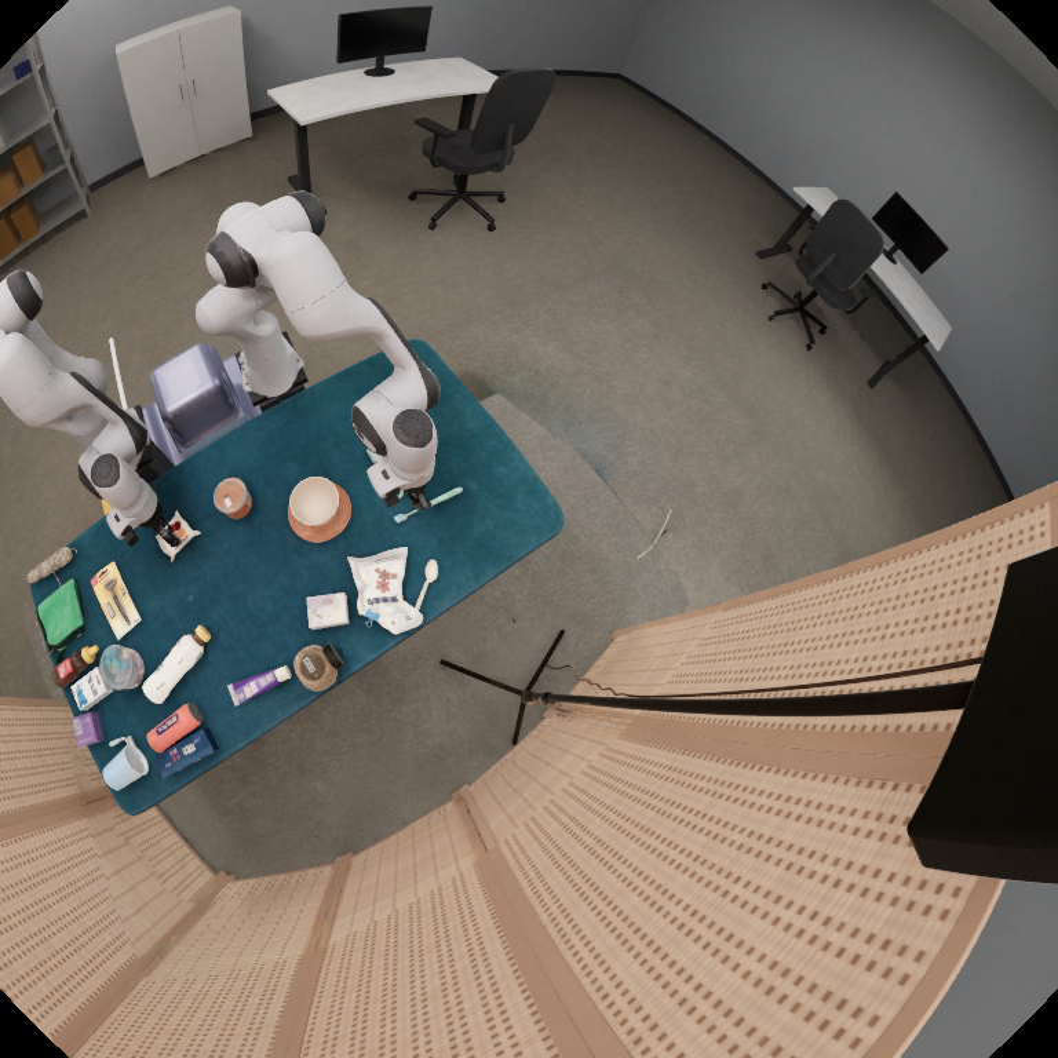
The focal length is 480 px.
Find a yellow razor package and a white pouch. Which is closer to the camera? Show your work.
Yellow razor package: at (126, 620), depth: about 88.2 cm
White pouch: at (383, 594), depth: about 105.4 cm
Depths: 88.2 < 105.4
Closer to the camera: yellow razor package
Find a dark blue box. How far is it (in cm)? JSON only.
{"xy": [196, 751], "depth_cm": 82.6}
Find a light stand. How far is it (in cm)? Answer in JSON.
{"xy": [1000, 756], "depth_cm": 15.8}
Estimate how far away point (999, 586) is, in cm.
40.9
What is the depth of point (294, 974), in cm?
64.3
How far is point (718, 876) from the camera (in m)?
0.448
